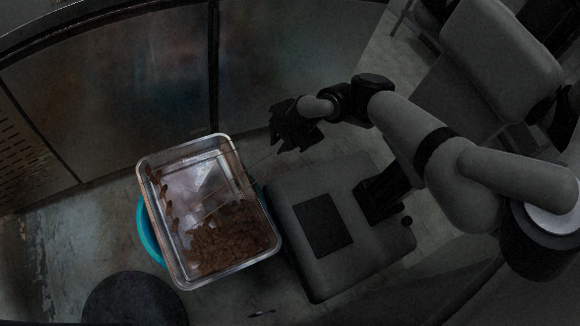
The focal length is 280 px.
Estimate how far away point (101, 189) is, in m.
1.038
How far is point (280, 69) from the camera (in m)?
0.866
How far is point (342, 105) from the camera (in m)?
0.379
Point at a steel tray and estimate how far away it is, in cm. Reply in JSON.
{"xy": [230, 164], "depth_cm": 81.3}
